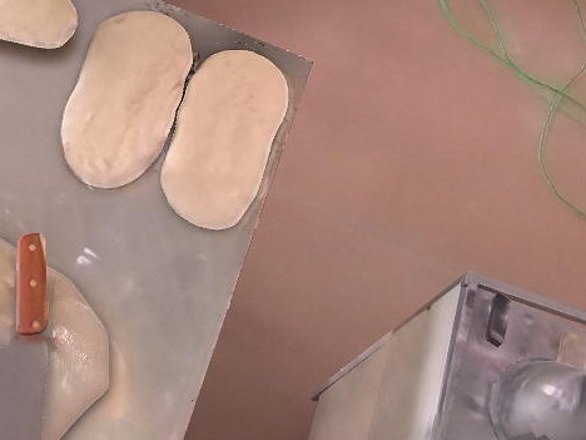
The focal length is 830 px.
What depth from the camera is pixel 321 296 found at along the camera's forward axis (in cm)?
187.2

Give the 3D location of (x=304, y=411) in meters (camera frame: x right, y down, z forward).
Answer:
(0.025, 0.406, 1.757)

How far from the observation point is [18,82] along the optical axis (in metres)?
1.009

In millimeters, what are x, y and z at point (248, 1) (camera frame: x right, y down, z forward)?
(-115, -565, 2150)

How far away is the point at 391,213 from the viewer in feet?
6.572

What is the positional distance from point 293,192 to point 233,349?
0.410 m

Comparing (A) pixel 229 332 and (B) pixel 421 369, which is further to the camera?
(A) pixel 229 332

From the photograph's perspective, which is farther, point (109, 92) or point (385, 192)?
point (385, 192)

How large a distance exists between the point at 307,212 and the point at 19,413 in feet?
3.954

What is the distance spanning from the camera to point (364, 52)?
7.148 ft

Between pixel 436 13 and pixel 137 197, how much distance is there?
153.0 cm

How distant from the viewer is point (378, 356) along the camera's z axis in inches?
53.81

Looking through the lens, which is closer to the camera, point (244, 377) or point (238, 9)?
point (244, 377)

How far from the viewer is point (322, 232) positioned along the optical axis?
1937 millimetres

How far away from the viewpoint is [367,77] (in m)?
2.148

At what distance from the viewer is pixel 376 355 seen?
1385mm

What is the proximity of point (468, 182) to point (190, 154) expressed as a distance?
121.8 centimetres

